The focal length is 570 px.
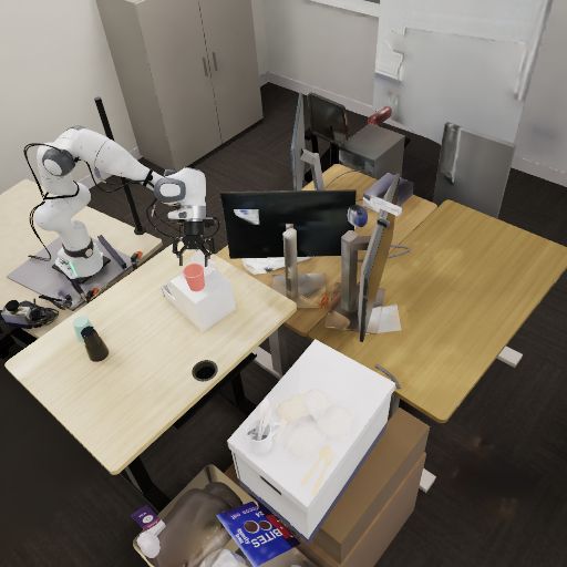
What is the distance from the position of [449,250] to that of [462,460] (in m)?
0.985

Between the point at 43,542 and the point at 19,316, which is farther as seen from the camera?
the point at 43,542

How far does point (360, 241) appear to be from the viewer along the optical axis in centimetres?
216.5

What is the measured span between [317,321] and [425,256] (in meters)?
0.629

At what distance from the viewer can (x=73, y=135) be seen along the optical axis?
6.684 ft

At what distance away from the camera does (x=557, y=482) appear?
2594 mm

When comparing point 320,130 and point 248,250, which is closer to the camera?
point 248,250

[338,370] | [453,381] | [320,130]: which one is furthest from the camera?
[320,130]

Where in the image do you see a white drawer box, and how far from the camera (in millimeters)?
(219,306), 2172 millimeters

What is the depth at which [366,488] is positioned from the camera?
1906mm

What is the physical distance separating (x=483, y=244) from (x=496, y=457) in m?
1.004

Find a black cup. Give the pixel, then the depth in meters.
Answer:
(92, 346), 2.065 meters

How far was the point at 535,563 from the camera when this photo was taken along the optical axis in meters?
2.366

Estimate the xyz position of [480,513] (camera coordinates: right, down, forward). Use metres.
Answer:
(0.864, 1.010, 2.522)

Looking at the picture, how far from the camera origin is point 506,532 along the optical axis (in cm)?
245.9

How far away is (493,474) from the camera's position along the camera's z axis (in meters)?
2.640

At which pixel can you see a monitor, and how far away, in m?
(298, 132), 2.549 m

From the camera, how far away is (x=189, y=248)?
2061 mm

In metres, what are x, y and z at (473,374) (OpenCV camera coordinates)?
(0.719, 0.346, 2.172)

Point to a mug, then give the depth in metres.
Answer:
[264, 442], 1.637 metres

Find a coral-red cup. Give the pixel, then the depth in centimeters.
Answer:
(193,275), 212.1 centimeters

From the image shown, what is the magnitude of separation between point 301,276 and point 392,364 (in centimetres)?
60.3
